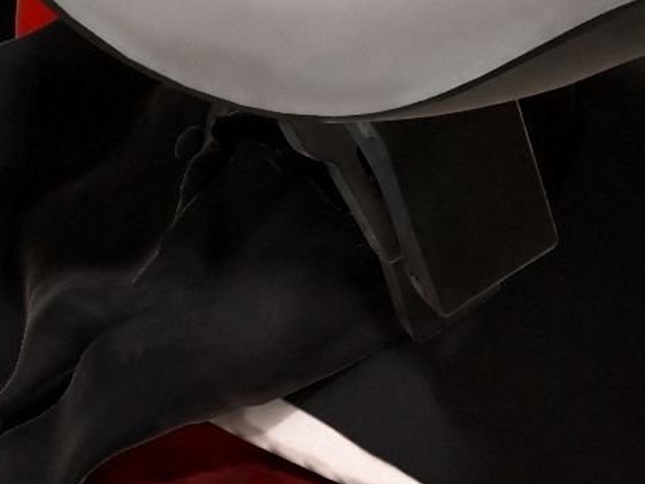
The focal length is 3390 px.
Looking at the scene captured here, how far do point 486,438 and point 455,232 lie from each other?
0.117 metres

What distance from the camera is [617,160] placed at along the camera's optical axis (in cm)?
72.7

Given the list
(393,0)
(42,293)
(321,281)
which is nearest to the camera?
(393,0)

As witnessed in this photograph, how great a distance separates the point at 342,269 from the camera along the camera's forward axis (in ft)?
2.369

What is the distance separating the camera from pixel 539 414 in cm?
72.6

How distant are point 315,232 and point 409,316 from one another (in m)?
0.044

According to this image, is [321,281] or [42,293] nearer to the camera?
[321,281]

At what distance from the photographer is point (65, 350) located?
767mm

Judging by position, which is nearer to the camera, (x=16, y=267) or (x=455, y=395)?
(x=455, y=395)

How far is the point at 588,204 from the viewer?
722 millimetres

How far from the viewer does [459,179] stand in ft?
2.020

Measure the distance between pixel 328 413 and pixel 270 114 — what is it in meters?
0.308

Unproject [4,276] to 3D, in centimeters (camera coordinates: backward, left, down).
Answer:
(-80.5, 7.5, 0.8)

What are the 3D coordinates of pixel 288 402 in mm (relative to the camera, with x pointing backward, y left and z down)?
(-745, 7, 35)

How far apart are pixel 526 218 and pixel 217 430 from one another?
0.490 feet

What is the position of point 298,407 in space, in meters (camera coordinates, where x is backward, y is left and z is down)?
(-0.745, 0.005, 0.036)

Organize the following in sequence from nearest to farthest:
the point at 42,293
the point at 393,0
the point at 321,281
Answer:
the point at 393,0 → the point at 321,281 → the point at 42,293

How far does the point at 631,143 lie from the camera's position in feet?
2.398

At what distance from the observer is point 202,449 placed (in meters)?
0.767

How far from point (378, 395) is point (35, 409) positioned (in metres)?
0.095

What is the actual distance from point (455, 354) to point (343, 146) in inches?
3.73

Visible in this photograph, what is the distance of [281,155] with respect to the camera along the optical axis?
73.4 centimetres
